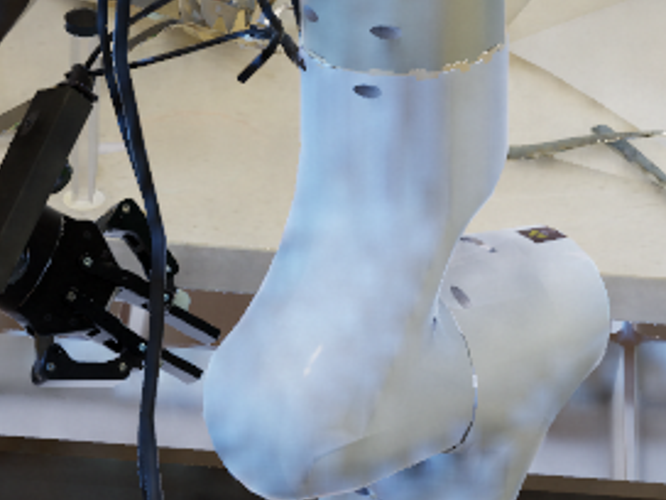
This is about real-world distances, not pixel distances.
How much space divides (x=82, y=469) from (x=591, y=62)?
0.594 m

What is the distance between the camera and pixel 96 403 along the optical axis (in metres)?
2.588

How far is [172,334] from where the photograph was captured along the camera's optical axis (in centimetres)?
267.4

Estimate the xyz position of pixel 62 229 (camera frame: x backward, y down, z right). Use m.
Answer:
(-2.260, -0.013, -0.171)

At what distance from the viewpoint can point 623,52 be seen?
8.913ft

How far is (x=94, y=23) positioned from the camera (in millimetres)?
2435

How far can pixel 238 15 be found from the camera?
270.1 cm

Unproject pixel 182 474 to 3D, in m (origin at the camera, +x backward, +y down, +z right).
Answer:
(-2.322, 0.146, -0.098)

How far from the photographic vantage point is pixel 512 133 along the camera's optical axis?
2624mm

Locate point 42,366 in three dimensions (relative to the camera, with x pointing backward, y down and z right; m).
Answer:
(-2.255, 0.073, -0.183)

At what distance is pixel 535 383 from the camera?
198.2 centimetres

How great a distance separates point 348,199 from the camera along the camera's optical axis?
1.896 meters

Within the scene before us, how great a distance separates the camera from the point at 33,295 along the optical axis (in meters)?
2.263
